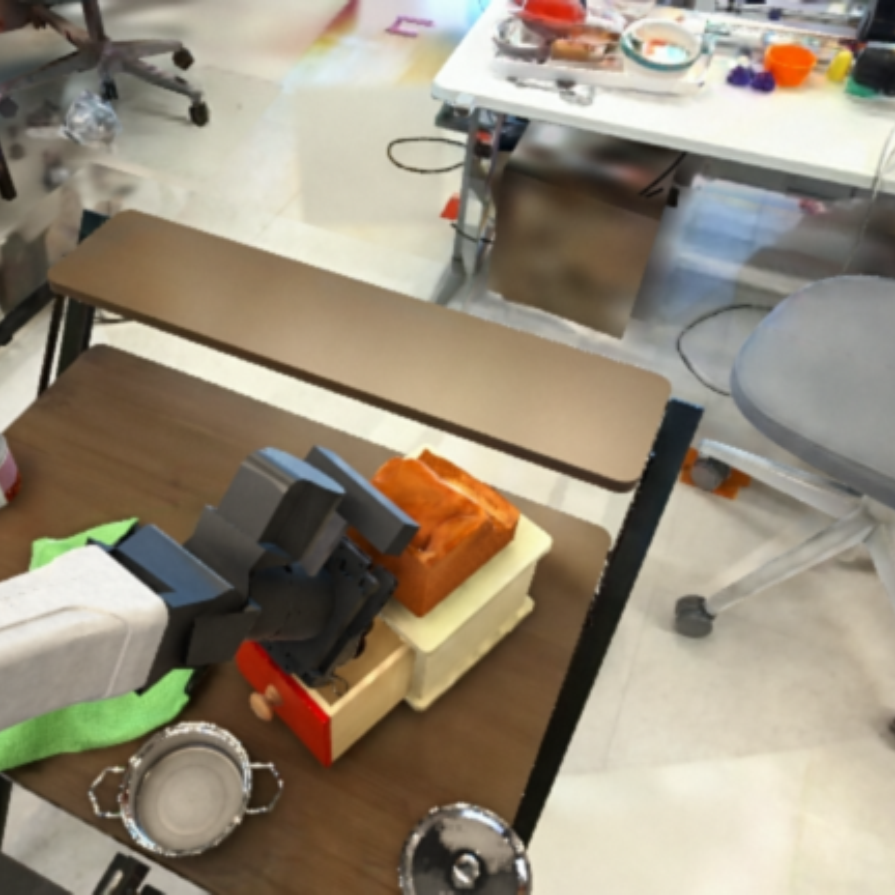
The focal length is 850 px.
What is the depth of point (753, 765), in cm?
139.8
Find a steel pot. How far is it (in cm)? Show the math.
Location: (189, 811)
Edges: (149, 738), (222, 843)
Size in pixels = sqrt((222 - 149)^2 + (843 - 738)^2) = 128 px
Physical size ≈ 10.1 cm
Depth = focal length * physical size / size in pixels = 850 * 10.1 / 128 = 67.1 cm
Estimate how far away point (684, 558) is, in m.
1.66
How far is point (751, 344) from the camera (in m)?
1.38
